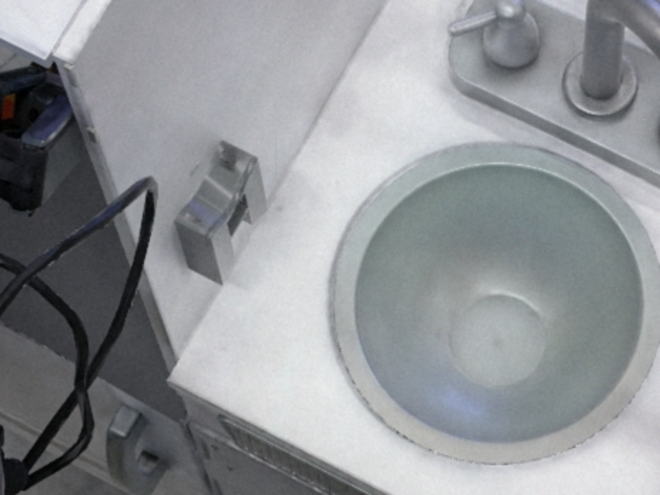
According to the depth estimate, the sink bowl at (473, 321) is 1.5 meters from the camera.
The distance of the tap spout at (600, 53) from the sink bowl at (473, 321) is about 0.2 meters.
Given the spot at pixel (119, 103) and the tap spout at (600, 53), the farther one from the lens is the tap spout at (600, 53).
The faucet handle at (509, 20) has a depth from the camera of 1.4 meters.
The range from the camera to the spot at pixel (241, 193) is 1.3 meters.
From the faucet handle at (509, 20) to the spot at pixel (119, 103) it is 0.3 meters.
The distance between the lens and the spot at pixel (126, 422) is 1.6 meters.
